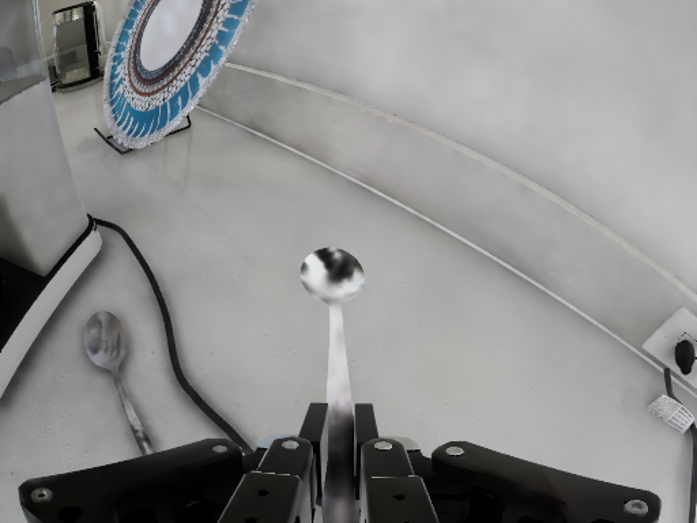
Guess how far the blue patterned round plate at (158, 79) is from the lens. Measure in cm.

41.9

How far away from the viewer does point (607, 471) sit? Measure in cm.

20.3

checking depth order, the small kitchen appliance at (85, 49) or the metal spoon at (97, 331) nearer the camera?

metal spoon

